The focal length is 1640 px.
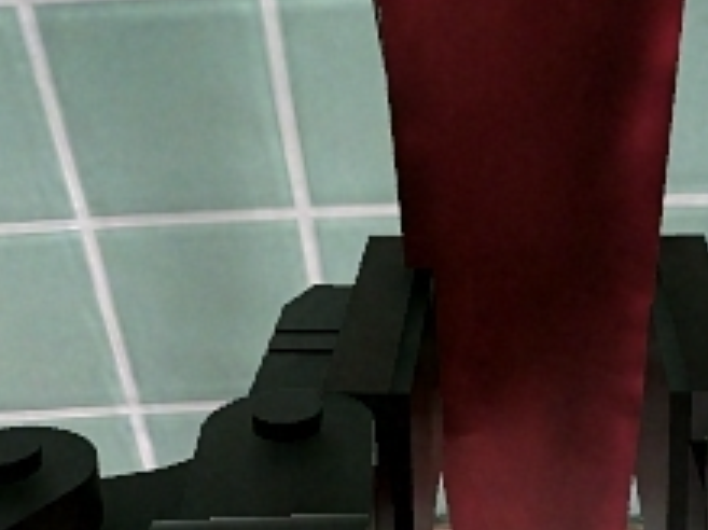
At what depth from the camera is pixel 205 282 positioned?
0.30 m

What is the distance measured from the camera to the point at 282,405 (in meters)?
0.11

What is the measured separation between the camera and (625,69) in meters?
0.12

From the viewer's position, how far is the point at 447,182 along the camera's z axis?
0.447 ft

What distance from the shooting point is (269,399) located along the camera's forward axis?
0.12 metres

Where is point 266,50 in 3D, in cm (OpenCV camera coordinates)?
(-1.4, -3.4, 26.3)

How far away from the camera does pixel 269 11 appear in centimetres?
25.8

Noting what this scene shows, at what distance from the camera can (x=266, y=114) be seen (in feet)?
0.89

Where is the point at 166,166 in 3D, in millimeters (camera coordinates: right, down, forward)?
(-32, -17, 281)

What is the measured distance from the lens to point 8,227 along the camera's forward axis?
292mm

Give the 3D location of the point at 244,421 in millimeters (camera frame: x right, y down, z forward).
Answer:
(-8, 11, 116)

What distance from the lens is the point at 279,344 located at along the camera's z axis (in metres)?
0.14
